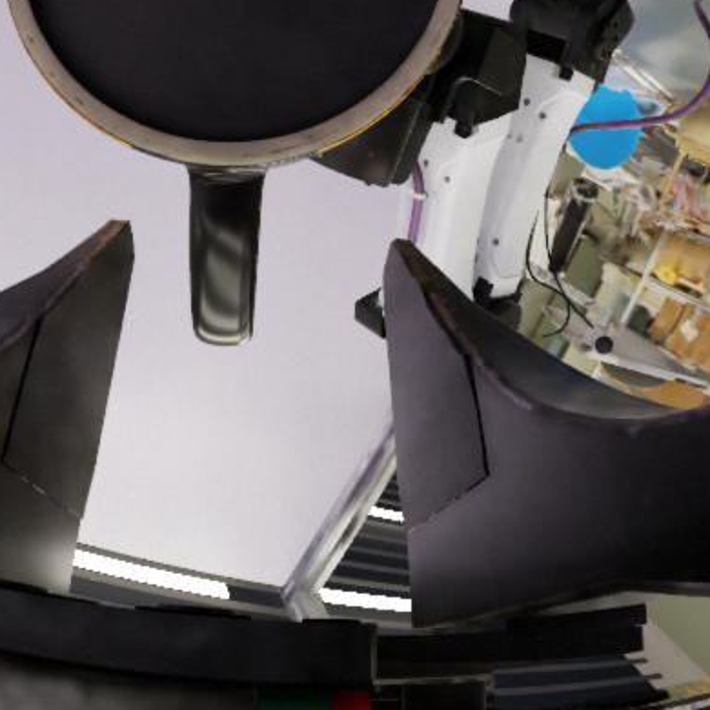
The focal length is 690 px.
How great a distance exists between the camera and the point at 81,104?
4.93 inches

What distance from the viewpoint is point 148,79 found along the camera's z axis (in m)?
0.129

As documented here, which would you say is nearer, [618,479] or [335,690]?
[335,690]

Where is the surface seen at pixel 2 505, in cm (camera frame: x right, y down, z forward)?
(-4.5, 2.1, 8.1)

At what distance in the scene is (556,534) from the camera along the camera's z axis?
0.215 ft

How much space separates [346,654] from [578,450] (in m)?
0.037

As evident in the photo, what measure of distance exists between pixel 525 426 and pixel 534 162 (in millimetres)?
489

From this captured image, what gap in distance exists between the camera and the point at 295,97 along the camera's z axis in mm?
133

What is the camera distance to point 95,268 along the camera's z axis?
0.112 m

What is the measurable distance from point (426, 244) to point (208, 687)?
464mm

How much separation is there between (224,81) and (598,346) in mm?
763

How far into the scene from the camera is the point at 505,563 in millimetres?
79

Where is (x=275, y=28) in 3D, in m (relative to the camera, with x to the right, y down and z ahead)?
(-0.016, -0.066, 0.129)

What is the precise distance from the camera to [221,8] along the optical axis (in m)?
0.127

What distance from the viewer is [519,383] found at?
8.1 cm

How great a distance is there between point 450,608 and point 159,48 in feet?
0.387

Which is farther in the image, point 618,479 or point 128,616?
point 618,479

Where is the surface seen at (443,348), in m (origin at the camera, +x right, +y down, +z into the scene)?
(0.013, -0.001, 0.103)

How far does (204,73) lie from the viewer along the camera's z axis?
130mm

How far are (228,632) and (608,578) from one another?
3.7 cm
